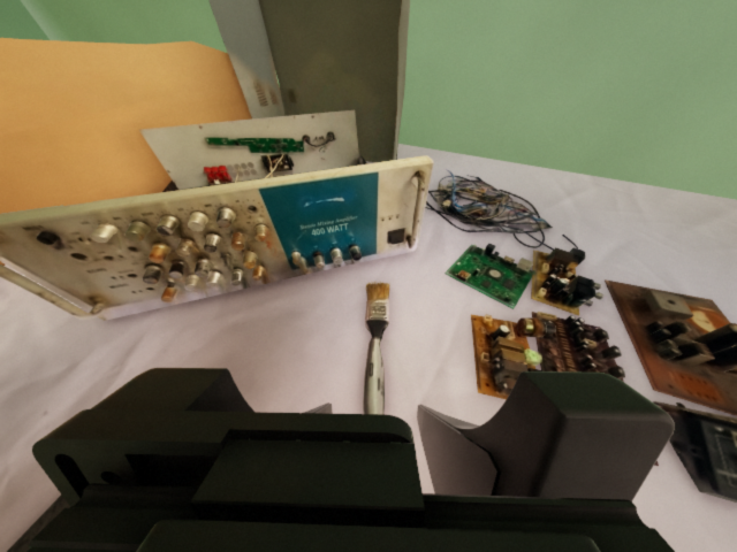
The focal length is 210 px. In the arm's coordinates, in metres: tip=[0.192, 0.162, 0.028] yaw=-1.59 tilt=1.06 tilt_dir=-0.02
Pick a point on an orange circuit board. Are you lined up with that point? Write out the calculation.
Orange circuit board: at (511, 353)
Spot straight below the gripper: (374, 425)
Offset right in the image ≈ 0.140 m
Offset up in the image ≈ 0.061 m
Image right, in the arm's axes = (cos(yaw), sin(yaw)) = (cos(-1.59), sin(-1.59)) = (-0.019, -1.000)
Image up, in the arm's axes = (-sin(yaw), cos(yaw)) = (1.000, -0.019)
Move = offset right · image right + offset up · image up = 0.140 · (-0.019, -1.000) + 0.061 · (1.000, -0.019) = (0.058, -0.141) m
Goal = tip + move = (0.192, 0.162) + (0.058, -0.141) = (0.250, 0.021) m
Distance to move = √(0.058² + (-0.141)²) = 0.152 m
Lined up (within 0.02 m)? 0.152 ≥ 0.02, so no
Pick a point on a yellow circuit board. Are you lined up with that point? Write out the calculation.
Yellow circuit board: at (578, 292)
Spot straight below the gripper: (374, 425)
Offset right in the image ≈ 0.253 m
Offset up in the image ≈ 0.138 m
Image right, in the arm's axes = (cos(yaw), sin(yaw)) = (cos(-1.59), sin(-1.59)) = (-0.019, -1.000)
Image up, in the arm's axes = (-sin(yaw), cos(yaw)) = (1.000, -0.019)
Move = offset right · image right + offset up · image up = 0.253 · (-0.019, -1.000) + 0.138 · (1.000, -0.019) = (0.133, -0.256) m
Goal = tip + move = (0.192, 0.162) + (0.133, -0.256) = (0.325, -0.094) m
Distance to move = √(0.133² + (-0.256)²) = 0.288 m
Lined up (within 0.02 m)? 0.288 ≥ 0.02, so no
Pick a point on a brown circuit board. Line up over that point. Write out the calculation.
Brown circuit board: at (658, 331)
Spot straight below the gripper: (374, 425)
Offset right in the image ≈ 0.323 m
Offset up in the image ≈ 0.093 m
Image right, in the arm's axes = (cos(yaw), sin(yaw)) = (cos(-1.59), sin(-1.59)) = (-0.019, -1.000)
Image up, in the arm's axes = (-sin(yaw), cos(yaw)) = (1.000, -0.019)
Move = offset right · image right + offset up · image up = 0.323 · (-0.019, -1.000) + 0.093 · (1.000, -0.019) = (0.087, -0.325) m
Goal = tip + move = (0.192, 0.162) + (0.087, -0.325) = (0.279, -0.163) m
Distance to move = √(0.087² + (-0.325)²) = 0.336 m
Lined up before moving (within 0.02 m)? 0.336 ≥ 0.02, so no
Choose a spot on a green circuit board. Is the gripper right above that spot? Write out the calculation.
Green circuit board: at (499, 284)
Spot straight below the gripper: (374, 425)
Offset right in the image ≈ 0.180 m
Offset up in the image ≈ 0.172 m
Image right, in the arm's axes = (cos(yaw), sin(yaw)) = (cos(-1.59), sin(-1.59)) = (-0.019, -1.000)
Image up, in the arm's axes = (-sin(yaw), cos(yaw)) = (1.000, -0.019)
Move = offset right · image right + offset up · image up = 0.180 · (-0.019, -1.000) + 0.172 · (1.000, -0.019) = (0.169, -0.183) m
Goal = tip + move = (0.192, 0.162) + (0.169, -0.183) = (0.361, -0.021) m
Distance to move = √(0.169² + (-0.183)²) = 0.249 m
Lined up (within 0.02 m)? 0.249 ≥ 0.02, so no
